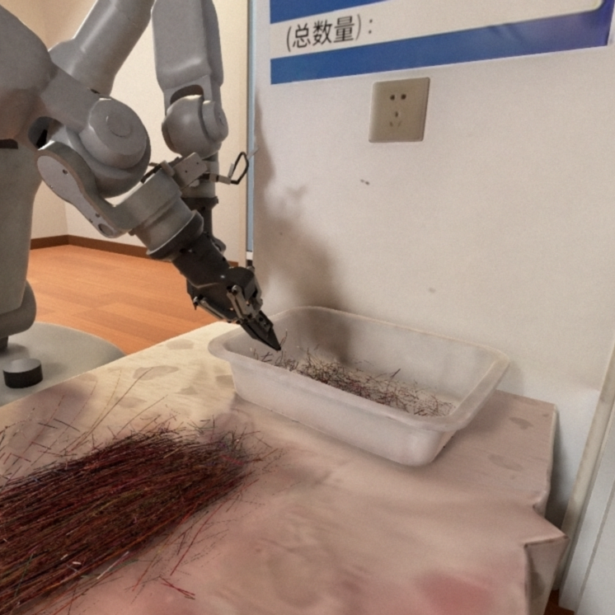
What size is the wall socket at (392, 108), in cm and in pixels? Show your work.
Real span ≈ 8.8 cm
Edge pixels: (371, 107), (426, 111)
Apparent span = √((426 − 371)² + (111 − 107)²) = 55 px
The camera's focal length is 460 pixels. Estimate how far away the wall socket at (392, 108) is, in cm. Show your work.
Distance from the camera = focal length × real span ÷ apparent span = 460 × 8.8 ÷ 55 = 73.6 cm
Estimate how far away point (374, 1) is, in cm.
68.6
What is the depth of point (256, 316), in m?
0.543
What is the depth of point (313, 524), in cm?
43.8
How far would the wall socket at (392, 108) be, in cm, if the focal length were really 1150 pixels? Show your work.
Distance from the camera = focal length × real span ÷ apparent span = 1150 × 8.8 ÷ 55 = 184.0 cm
